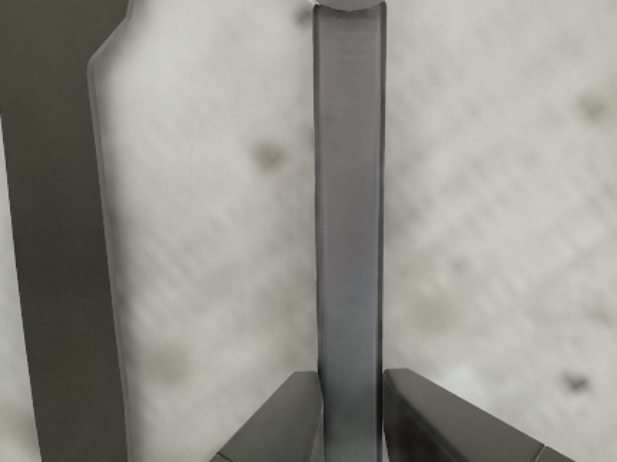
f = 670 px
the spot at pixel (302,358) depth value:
5.2 inches
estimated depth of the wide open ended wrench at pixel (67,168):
4.6 inches
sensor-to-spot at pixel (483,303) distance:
5.2 inches
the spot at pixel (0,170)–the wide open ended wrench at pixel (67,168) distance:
0.6 inches
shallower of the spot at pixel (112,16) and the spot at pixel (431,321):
the spot at pixel (112,16)
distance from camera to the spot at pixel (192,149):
4.8 inches
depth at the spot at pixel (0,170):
4.8 inches
